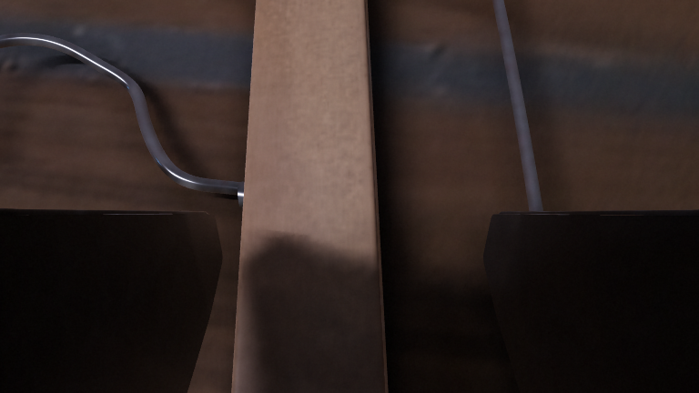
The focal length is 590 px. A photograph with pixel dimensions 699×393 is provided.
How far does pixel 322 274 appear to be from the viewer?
0.116 meters

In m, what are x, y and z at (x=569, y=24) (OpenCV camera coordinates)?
(0.061, -0.048, 0.165)

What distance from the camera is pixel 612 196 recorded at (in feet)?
0.460

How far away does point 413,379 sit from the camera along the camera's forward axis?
121 millimetres

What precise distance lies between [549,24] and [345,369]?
0.113 meters

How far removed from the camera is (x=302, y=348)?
110mm

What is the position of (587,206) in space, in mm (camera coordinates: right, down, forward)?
(56, 2, 139)

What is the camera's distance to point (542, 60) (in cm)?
15.9

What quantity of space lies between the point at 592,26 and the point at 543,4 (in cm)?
1.5

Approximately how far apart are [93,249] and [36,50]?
0.409 ft

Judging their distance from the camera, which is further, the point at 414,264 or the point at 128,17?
the point at 128,17

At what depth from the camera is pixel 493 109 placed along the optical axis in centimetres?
15.1

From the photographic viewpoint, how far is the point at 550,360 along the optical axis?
78mm

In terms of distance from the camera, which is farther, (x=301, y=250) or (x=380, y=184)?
(x=380, y=184)

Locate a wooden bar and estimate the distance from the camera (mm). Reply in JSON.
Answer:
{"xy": [305, 336], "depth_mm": 111}

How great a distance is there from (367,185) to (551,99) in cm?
6.1

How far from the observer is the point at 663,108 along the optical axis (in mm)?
152
